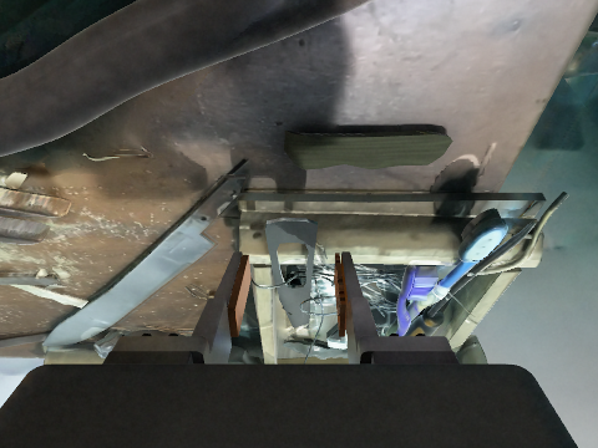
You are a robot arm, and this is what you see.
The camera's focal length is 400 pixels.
1. depth of the purple toothbrush at column 417, row 280
~21.3 centimeters
2. distance from the blue toothbrush at column 479, row 235 to the spot at pixel column 394, row 149?
~5.6 centimeters
3. What's the 3D distance the flat grey metal strip at column 290, row 295 to the spot at pixel column 456, row 61?
~15.9 centimeters
4. Estimate how far from the lens the spot at pixel column 511, row 31 is.
~15.0 centimeters
5. When you look at this photo, can you tell me which of the two, the large grey blade at column 110, row 312 or the blue toothbrush at column 479, row 235, is positioned farther away from the camera that took it?
the large grey blade
